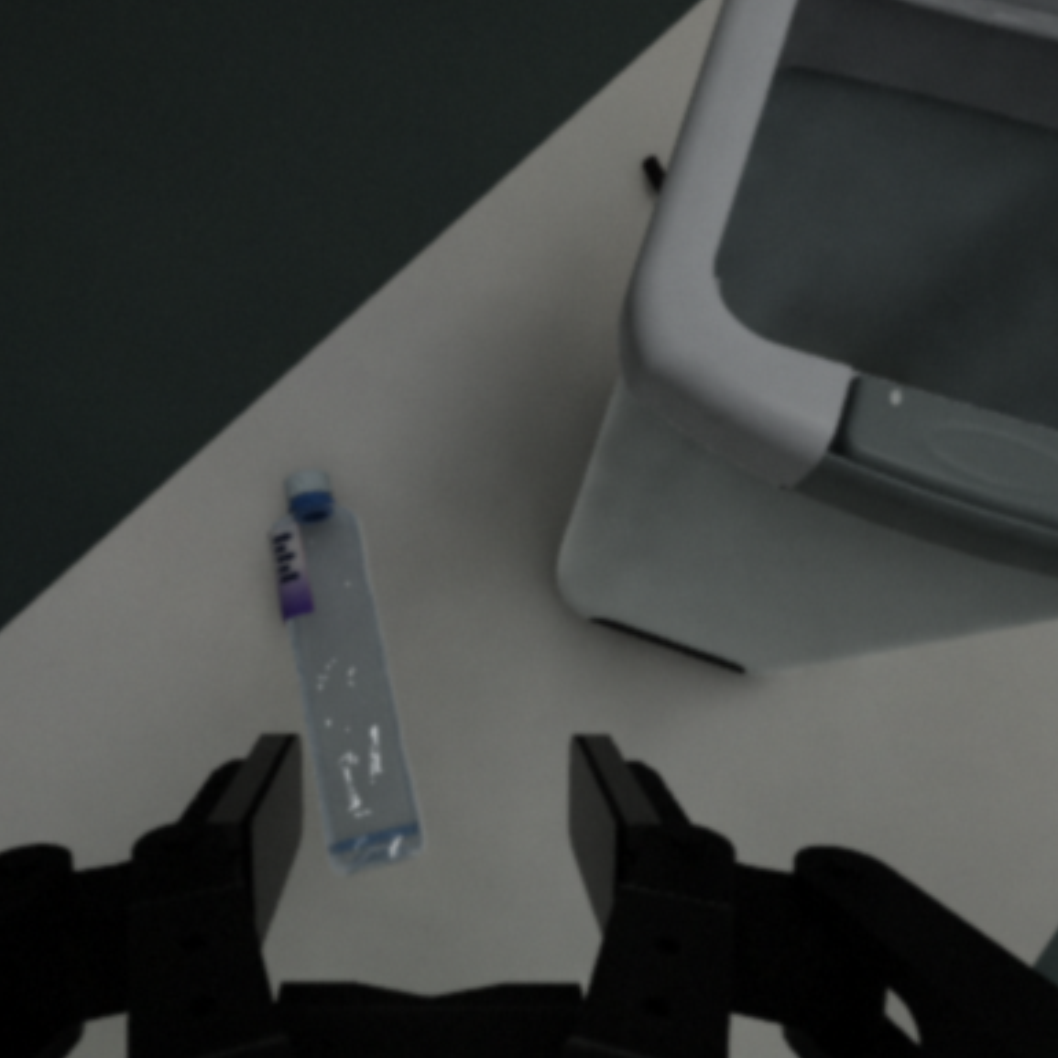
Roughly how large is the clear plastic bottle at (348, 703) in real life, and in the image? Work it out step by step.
Physical span ≈ 22.5 cm
Edge pixels: (306, 491), (381, 867)
Span in pixels = sqrt((381 - 306)^2 + (867 - 491)^2) = 383 px
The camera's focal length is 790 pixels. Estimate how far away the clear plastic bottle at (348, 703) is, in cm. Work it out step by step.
Depth = focal length * physical span / span in pixels = 790 * 22.5 / 383 = 46.4 cm
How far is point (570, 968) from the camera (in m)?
0.452
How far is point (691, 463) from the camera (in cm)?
23.4
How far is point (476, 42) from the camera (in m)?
1.631
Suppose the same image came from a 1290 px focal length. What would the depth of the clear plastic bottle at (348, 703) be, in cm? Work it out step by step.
Depth = focal length * physical span / span in pixels = 1290 * 22.5 / 383 = 75.8 cm
